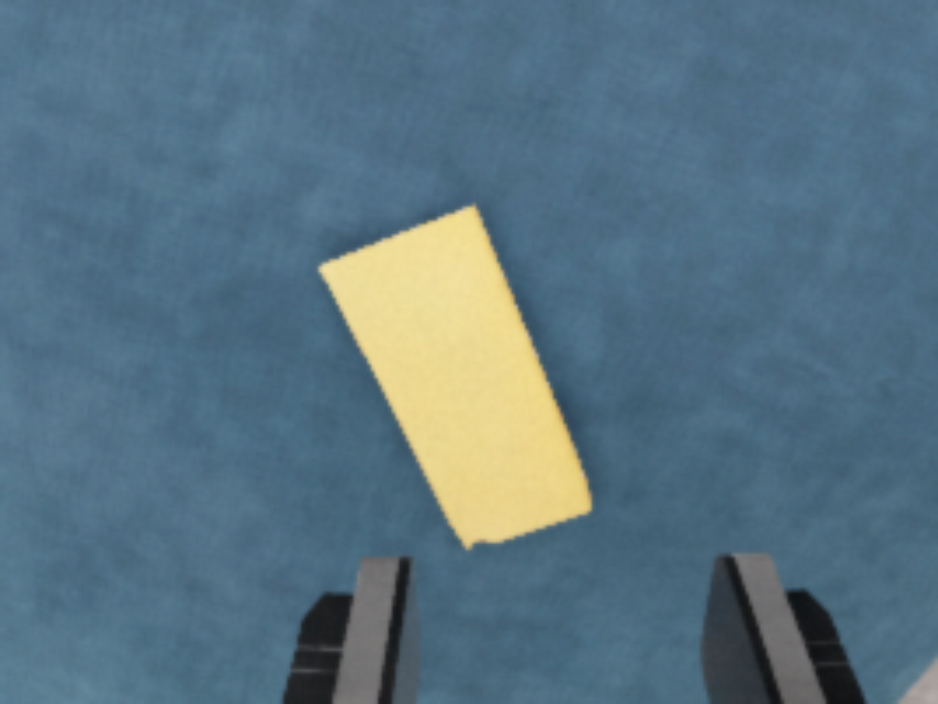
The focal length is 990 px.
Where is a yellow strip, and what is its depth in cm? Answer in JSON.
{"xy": [470, 344], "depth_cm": 26.6}
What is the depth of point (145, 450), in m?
0.286
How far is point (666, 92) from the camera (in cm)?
23.3
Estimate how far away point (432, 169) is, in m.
0.243
